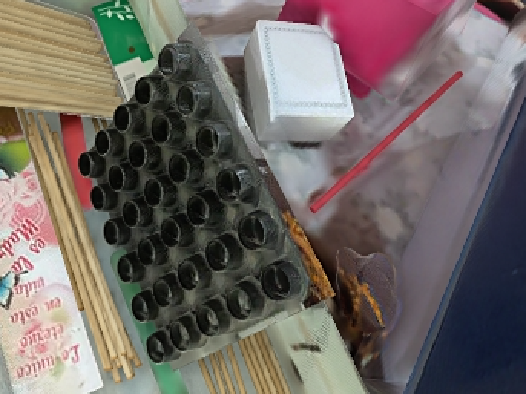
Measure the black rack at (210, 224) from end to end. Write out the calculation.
Physical size ≈ 12.7 cm
Edge pixels: (127, 102), (248, 337)
Size in the image = √((248 − 127)² + (337 − 102)²) = 264 px
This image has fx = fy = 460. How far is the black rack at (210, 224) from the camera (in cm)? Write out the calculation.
Depth = focal length × physical size ÷ size in the image = 460 × 12.7 ÷ 264 = 22.1 cm
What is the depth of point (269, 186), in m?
0.189
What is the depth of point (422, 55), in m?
0.247
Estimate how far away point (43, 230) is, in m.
0.262
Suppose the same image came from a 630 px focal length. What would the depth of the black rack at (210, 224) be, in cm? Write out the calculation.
Depth = focal length × physical size ÷ size in the image = 630 × 12.7 ÷ 264 = 30.3 cm
